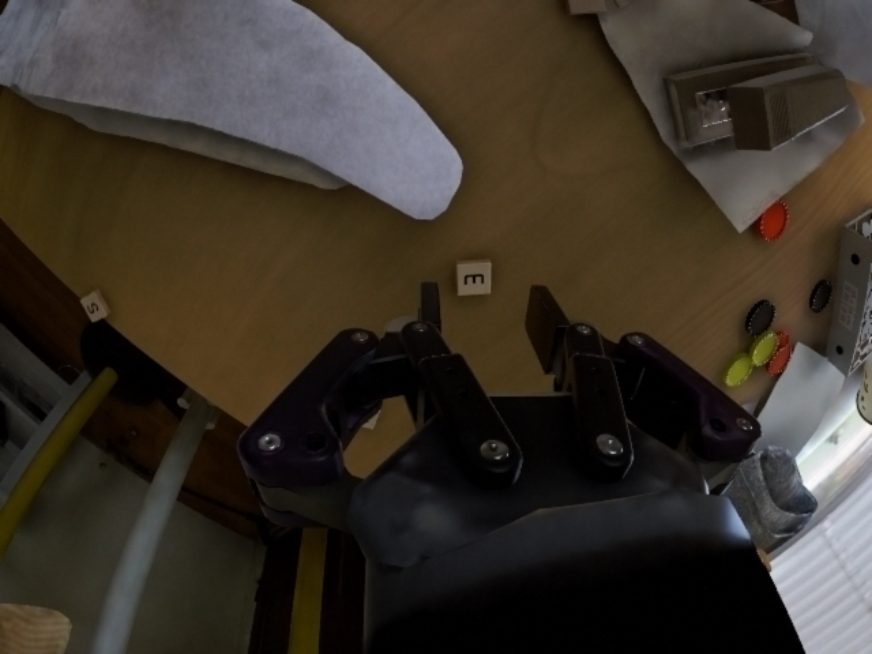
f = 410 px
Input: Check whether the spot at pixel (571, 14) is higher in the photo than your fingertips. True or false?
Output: true
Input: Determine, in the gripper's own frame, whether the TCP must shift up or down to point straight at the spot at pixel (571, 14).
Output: up
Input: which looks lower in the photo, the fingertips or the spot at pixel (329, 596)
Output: the spot at pixel (329, 596)
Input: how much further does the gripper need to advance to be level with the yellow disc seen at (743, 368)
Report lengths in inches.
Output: 2.3 in
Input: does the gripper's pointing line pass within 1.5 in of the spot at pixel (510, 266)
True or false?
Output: true
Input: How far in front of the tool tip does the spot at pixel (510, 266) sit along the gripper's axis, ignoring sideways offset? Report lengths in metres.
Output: 0.055 m
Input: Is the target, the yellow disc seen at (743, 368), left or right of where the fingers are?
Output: right
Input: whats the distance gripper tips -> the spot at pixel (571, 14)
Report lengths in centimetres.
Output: 15.4 cm
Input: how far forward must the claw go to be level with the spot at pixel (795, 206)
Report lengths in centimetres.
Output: 6.1 cm
